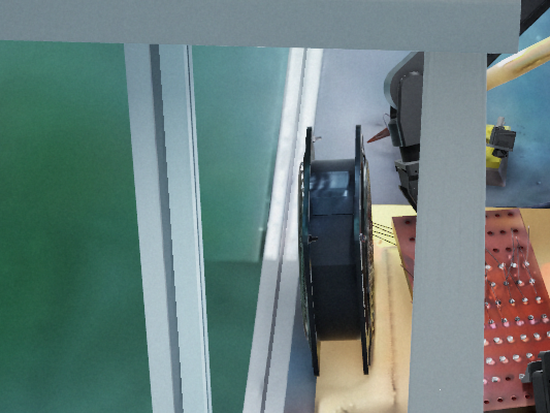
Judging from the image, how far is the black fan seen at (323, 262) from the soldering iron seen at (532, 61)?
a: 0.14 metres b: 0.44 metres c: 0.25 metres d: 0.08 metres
b: 0.44 metres
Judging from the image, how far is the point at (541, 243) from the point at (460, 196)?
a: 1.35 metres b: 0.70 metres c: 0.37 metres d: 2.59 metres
a: 1.35 metres
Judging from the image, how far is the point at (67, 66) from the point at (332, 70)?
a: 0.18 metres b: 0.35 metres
b: 0.35 metres
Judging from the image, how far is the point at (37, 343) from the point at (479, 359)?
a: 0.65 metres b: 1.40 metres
b: 1.40 metres
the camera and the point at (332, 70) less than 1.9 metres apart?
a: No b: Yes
a: No
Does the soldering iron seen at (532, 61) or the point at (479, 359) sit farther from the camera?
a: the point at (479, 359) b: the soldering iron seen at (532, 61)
b: the soldering iron seen at (532, 61)
